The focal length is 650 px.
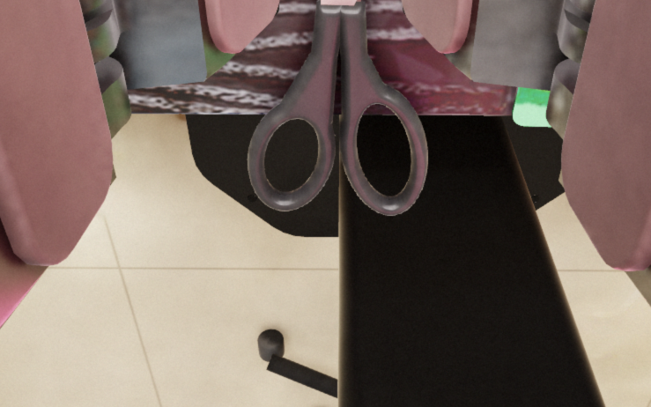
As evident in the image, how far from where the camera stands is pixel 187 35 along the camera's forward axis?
109 mm

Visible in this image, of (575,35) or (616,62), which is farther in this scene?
(575,35)

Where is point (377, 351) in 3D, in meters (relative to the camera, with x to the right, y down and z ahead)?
(0.029, 0.081, 0.360)

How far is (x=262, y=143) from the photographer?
223 mm

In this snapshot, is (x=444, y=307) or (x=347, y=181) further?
(x=347, y=181)

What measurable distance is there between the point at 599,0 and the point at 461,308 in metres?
0.328

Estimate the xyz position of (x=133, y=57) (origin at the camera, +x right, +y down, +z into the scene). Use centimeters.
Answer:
(-3.2, -2.4, 10.9)

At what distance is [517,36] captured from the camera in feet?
0.348

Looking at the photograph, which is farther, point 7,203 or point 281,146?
point 281,146

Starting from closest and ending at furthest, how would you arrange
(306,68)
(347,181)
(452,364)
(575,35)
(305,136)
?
(575,35)
(306,68)
(452,364)
(347,181)
(305,136)

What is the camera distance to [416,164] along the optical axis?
0.228 meters

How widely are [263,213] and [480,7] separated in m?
0.801

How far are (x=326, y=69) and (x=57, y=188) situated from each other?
0.472ft

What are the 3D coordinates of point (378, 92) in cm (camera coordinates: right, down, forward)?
(1.7, -3.6, 21.0)

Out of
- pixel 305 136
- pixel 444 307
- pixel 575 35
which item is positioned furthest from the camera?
pixel 305 136

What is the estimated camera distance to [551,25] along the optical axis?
0.103 metres

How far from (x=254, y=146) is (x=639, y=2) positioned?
0.565 ft

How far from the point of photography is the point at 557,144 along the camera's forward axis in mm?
816

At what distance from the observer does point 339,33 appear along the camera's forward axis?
0.199 meters

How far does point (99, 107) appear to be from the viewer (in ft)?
0.259

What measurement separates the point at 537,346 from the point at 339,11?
244mm

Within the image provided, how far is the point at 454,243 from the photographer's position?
0.426m
